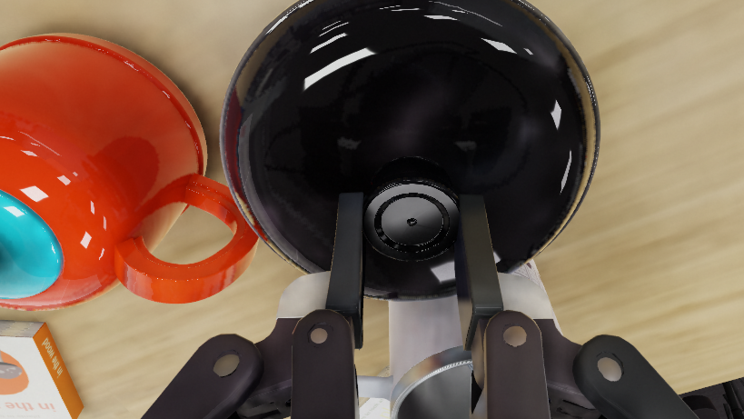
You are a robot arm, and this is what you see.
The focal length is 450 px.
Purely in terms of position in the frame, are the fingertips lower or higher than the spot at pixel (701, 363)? higher
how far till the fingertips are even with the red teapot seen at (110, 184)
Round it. 1 inch
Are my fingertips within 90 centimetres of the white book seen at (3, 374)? yep
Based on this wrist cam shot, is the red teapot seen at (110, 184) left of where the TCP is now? yep
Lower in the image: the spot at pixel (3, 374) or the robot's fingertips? the spot at pixel (3, 374)
